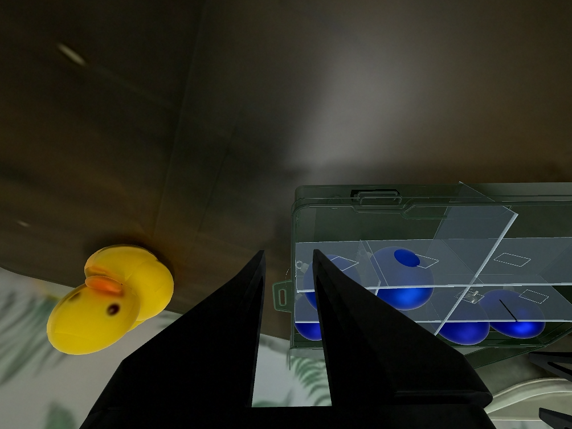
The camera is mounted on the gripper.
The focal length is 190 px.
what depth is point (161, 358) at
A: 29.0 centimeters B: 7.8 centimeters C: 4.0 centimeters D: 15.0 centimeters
C
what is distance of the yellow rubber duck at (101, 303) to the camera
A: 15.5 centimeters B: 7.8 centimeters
A
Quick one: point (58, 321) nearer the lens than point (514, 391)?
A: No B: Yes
B
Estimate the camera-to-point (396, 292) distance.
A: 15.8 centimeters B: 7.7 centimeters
A
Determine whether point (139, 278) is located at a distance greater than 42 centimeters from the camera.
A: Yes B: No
B
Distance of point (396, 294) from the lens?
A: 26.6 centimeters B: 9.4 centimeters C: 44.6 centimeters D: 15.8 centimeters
D
